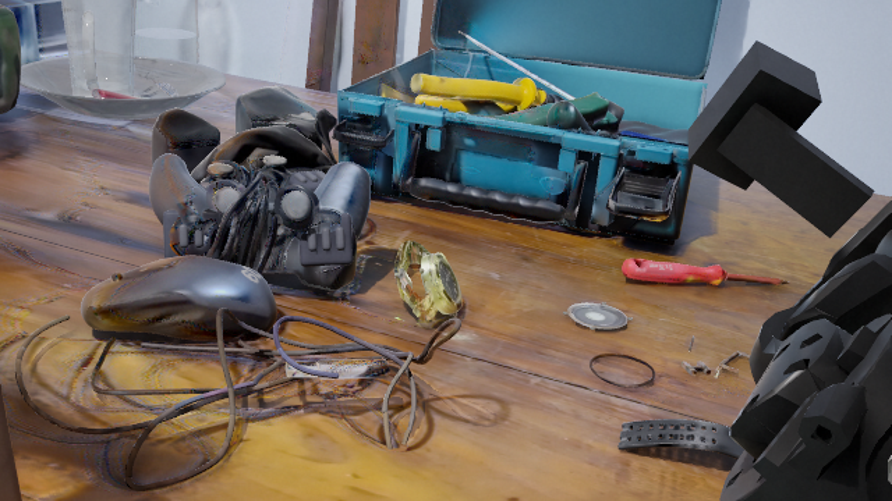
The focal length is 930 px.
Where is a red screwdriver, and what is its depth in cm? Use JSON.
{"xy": [678, 269], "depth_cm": 71.7}
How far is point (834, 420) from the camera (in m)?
0.187
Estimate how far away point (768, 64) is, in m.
0.312
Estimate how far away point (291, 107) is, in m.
0.862
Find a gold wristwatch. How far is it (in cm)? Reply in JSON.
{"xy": [439, 295], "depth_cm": 61.5}
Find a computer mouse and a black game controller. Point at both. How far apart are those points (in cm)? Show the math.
Computer mouse: at (154, 302), depth ≈ 55.3 cm
Black game controller: at (268, 234), depth ≈ 62.7 cm
Difference across the image ≈ 6.8 cm
Depth difference = 62.7 − 55.3 = 7.4 cm
Distance = √(difference across the image² + depth difference²) = √(6.8² + 7.4²) = 10.0 cm
